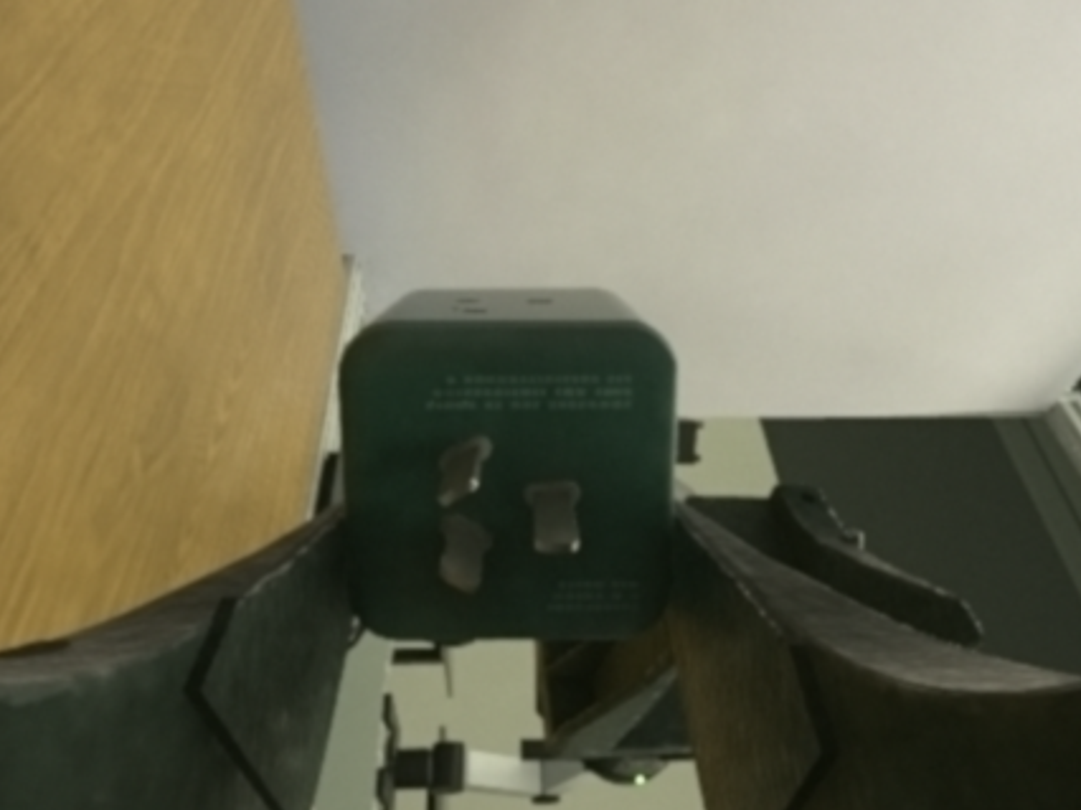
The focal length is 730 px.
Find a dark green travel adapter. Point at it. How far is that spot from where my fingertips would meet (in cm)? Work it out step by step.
Where the fingertips would meet: at (507, 487), depth ≈ 13.9 cm
Dark green travel adapter: at (475, 458), depth ≈ 11.2 cm
Forward = object depth - fingertip depth = 11.2 - 13.9 = -2.7 cm
Right of the fingertips ≈ -0.4 cm
Down from the fingertips ≈ -0.9 cm
Distance = √(forward² + right² + down²) = √((-2.7)² + (-0.4)² + (-0.9)²) = 2.9 cm
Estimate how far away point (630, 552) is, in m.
0.123
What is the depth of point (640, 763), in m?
0.324
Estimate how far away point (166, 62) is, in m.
0.312
